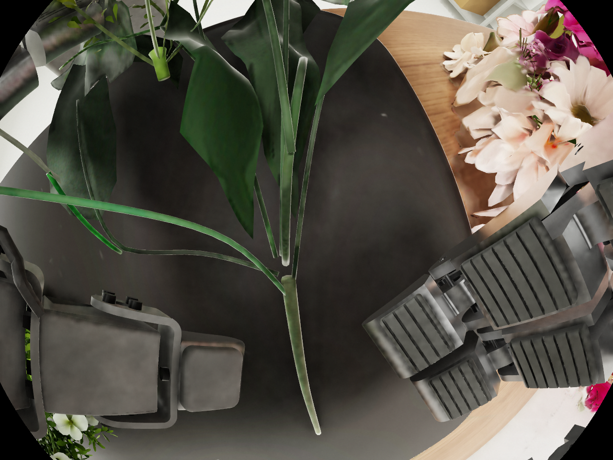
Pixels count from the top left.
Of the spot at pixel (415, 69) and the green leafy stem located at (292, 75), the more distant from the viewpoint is the spot at pixel (415, 69).
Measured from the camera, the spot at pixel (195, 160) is 105 mm away.
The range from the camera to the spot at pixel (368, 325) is 65 mm.
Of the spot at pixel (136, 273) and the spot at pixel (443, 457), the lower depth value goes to the spot at pixel (136, 273).
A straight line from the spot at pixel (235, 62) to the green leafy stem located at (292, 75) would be 86 mm long.
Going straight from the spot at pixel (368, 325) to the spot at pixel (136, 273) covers 113 mm.
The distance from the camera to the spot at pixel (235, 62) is 107 mm.
